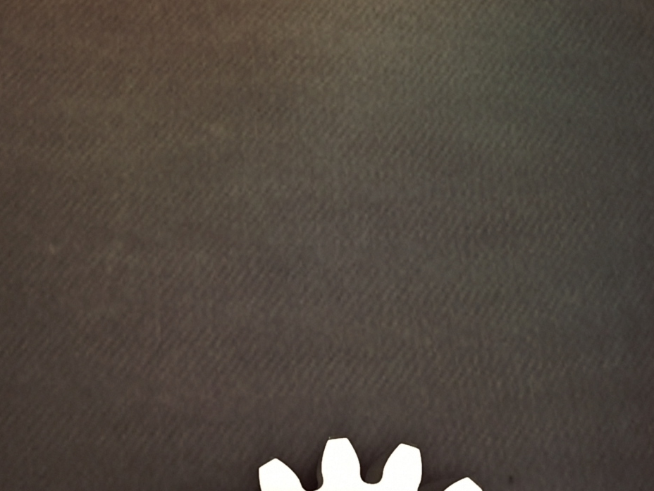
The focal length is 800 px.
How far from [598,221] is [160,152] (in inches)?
2.87

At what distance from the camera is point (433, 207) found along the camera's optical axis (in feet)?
0.431

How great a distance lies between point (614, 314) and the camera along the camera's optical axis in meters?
0.127

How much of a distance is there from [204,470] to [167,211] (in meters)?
0.041

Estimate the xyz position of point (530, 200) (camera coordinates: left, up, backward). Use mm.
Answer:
(-34, 7, -132)

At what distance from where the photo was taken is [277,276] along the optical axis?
0.417ft

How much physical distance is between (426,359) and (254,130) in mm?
47

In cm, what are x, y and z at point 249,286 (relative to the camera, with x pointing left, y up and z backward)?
(1.2, -0.6, -12.6)

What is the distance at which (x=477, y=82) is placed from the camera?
0.455 feet

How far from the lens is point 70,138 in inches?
5.22

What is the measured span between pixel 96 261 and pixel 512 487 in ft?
0.237

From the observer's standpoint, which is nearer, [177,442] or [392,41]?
[177,442]

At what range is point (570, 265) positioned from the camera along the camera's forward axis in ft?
0.424

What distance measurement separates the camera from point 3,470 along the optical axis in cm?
11.7

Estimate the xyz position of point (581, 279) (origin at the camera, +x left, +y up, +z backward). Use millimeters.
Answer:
(-41, -5, -129)

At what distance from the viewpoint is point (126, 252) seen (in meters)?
0.127

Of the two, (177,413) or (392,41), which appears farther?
(392,41)

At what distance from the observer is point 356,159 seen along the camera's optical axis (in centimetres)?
13.3

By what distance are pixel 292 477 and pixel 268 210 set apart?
49 millimetres
